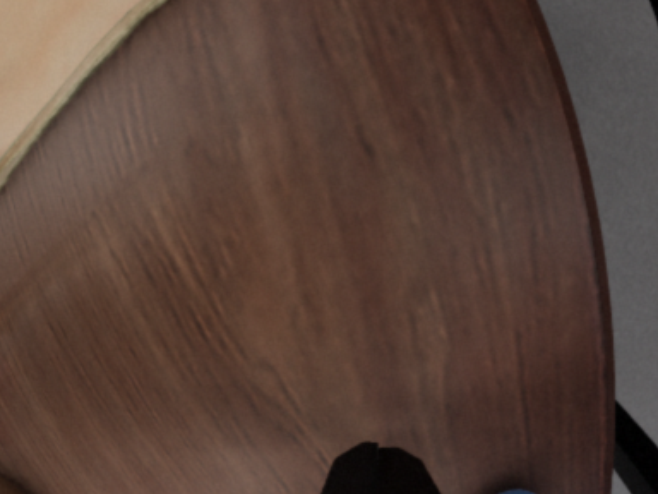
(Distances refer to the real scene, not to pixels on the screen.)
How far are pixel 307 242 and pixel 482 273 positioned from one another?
0.047 meters

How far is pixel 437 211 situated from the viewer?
0.323 feet

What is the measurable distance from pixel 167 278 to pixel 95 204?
0.031m

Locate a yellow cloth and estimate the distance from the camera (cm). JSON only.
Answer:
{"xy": [9, 16], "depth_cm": 8.8}

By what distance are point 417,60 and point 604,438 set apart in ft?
0.465

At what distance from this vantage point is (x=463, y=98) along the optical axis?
0.300 ft

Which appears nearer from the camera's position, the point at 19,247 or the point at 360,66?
the point at 360,66

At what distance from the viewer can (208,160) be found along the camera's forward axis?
0.329 feet

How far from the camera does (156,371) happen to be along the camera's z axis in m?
0.117

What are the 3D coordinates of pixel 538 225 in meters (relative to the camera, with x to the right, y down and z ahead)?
(0.055, -0.006, 0.097)

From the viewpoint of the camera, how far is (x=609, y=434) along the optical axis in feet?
0.371

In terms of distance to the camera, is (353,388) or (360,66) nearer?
(360,66)

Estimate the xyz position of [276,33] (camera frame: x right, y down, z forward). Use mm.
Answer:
(-14, -53, 91)

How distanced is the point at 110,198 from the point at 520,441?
5.87 inches

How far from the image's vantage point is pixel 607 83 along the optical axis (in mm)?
628

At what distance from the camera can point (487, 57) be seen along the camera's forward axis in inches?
3.47

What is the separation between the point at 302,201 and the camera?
0.101m
